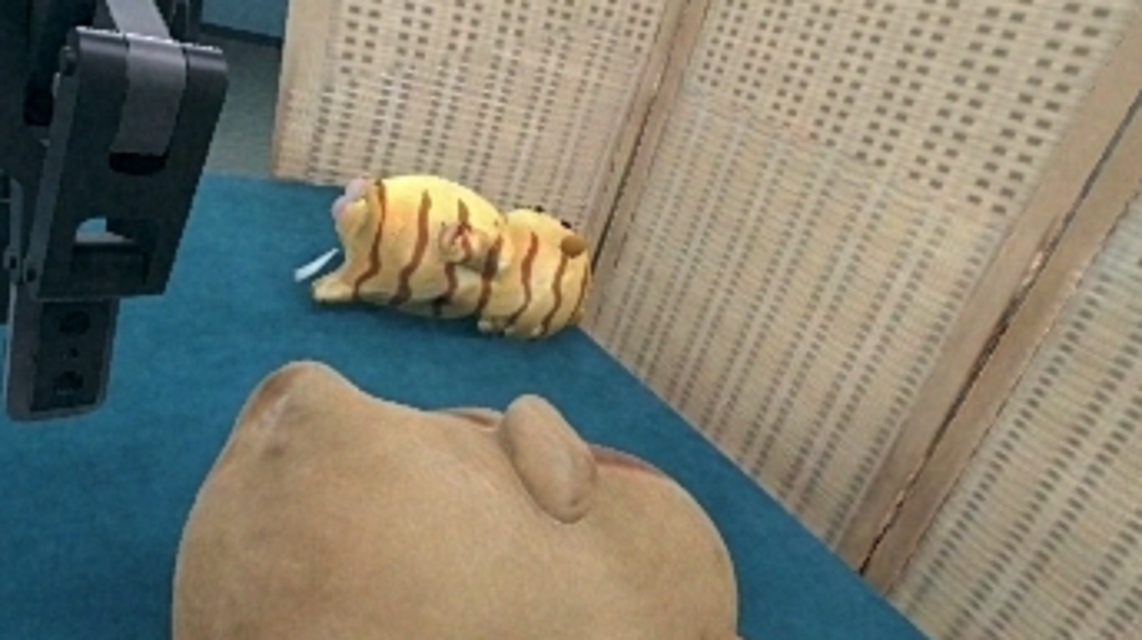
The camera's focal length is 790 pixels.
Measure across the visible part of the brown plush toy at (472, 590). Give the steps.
Physical size ~ 20.0 cm
Opposite edges: (172, 590), (736, 590)
Apparent size = 736 - 172 = 564 px
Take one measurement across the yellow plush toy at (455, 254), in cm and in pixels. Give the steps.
Physical size ~ 21.1 cm
Opposite edges: (336, 231), (590, 280)
Apparent size = sqrt((590 - 336)**2 + (280 - 231)**2) = 259 px
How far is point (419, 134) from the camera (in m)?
0.926
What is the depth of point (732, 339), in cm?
95.5
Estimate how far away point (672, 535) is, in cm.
29.2
